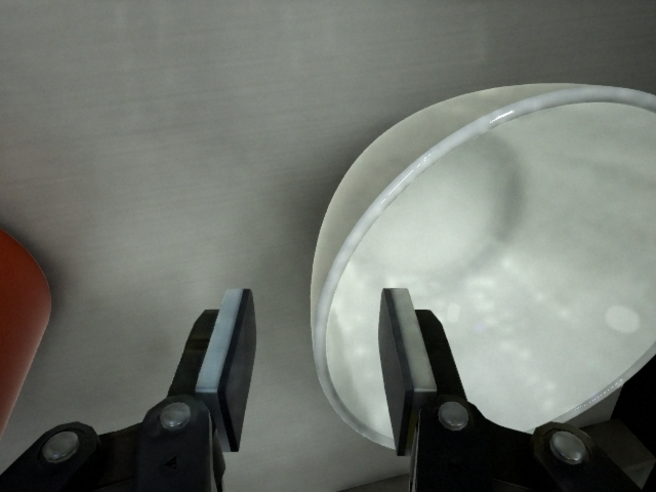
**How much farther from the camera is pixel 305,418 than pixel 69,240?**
3.2 inches more distance.

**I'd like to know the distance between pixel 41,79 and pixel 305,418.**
That's roughly 8.0 inches.

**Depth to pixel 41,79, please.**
It's roughly 5.6 inches from the lens.

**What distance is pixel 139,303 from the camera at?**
7.6 inches or so.

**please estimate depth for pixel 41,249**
The camera is 6.7 inches from pixel 41,249.

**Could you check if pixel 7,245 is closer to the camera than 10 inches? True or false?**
True.

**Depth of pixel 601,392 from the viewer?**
Somewhere near 6.6 inches.

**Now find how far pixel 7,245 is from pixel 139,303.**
They're about 2.1 inches apart.

